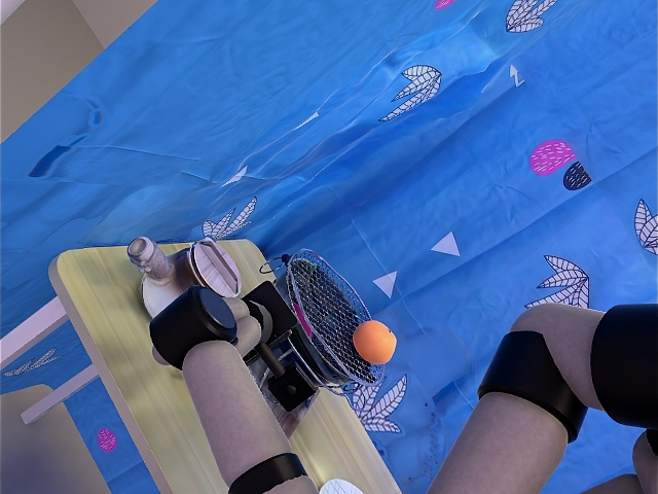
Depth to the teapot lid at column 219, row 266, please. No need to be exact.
0.90 m
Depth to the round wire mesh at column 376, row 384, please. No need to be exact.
1.00 m
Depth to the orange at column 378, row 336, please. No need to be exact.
0.99 m
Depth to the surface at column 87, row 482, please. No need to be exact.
1.57 m
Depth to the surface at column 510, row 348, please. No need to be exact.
0.53 m
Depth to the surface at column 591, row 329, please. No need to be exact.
0.49 m
